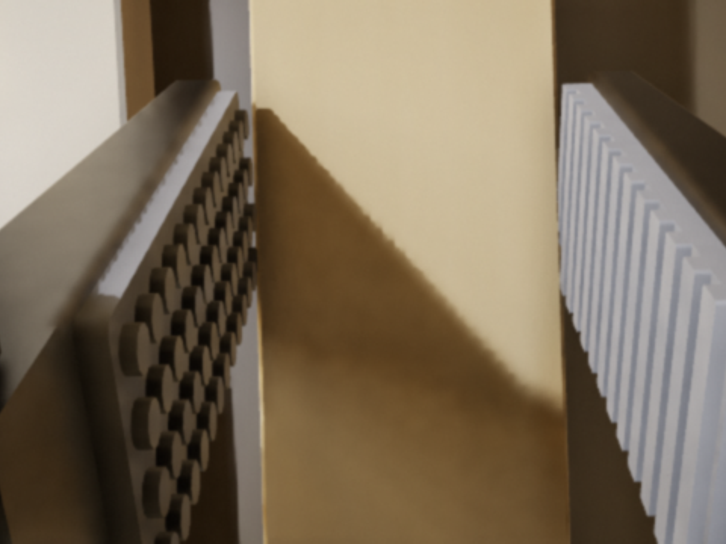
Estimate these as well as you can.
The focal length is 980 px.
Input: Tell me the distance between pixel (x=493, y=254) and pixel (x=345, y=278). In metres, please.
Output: 0.016 meters.
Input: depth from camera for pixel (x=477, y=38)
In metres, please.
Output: 0.107 meters.
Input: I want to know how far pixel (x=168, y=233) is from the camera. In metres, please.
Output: 0.070 meters.
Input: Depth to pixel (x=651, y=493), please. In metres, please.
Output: 0.070 meters.
